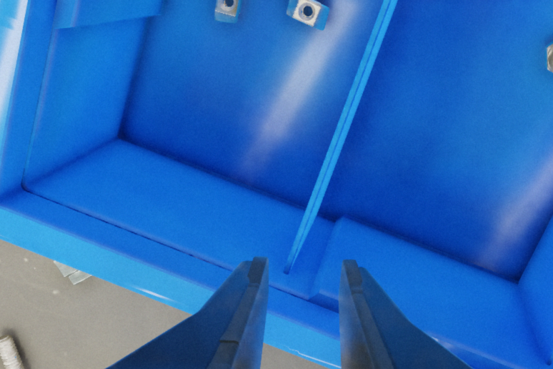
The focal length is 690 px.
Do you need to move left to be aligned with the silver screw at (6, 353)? yes
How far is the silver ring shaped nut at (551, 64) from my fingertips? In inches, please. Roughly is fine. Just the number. 5
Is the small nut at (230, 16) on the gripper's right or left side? left
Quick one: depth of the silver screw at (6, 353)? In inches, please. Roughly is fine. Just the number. 12
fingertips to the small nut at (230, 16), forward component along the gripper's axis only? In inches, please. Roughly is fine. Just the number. 5
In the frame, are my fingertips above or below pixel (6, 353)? above
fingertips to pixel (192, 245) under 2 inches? no
